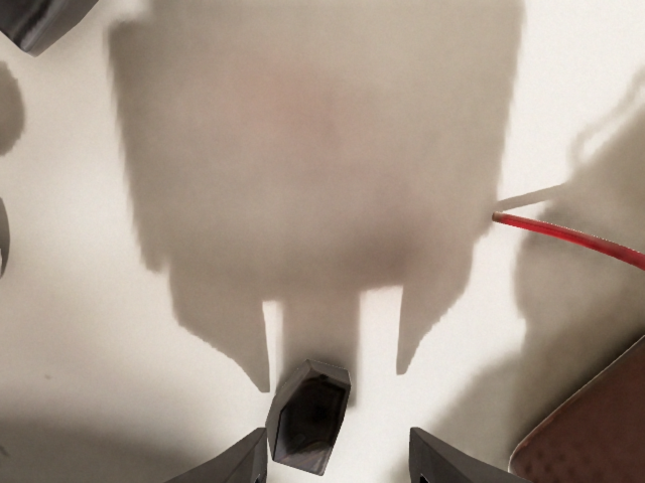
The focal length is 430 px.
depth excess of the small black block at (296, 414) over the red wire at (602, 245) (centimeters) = 2.1
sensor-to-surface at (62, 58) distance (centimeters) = 10.5
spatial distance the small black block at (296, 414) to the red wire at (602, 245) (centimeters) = 10.4
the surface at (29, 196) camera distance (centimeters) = 11.6
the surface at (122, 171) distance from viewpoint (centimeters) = 11.7
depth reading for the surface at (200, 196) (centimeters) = 12.2
